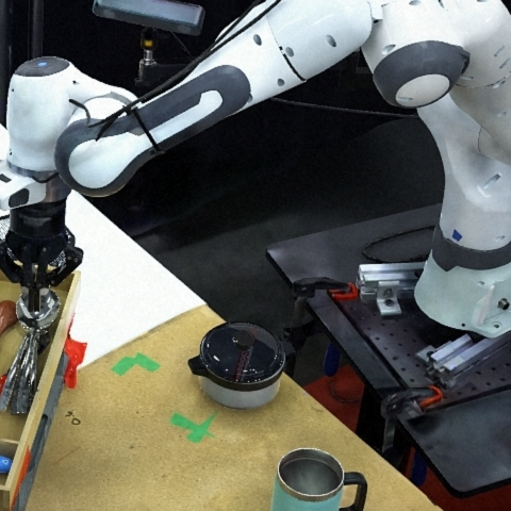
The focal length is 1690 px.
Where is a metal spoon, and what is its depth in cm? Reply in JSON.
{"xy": [38, 322], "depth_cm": 237.5}
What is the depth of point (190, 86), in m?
2.033
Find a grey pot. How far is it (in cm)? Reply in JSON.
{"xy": [212, 389], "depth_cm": 244.9}
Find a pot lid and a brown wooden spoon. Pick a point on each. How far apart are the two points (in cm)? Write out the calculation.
Pot lid: at (230, 345), depth ≈ 244.3 cm
Brown wooden spoon: at (3, 322), depth ≈ 237.4 cm
Difference across the image ≈ 32.3 cm
Depth difference = 244.3 − 237.4 = 6.9 cm
Straight-line distance = √(difference across the image² + depth difference²) = √(32.3² + 6.9²) = 33.0 cm
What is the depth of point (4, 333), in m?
2.370
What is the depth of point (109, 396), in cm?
246.2
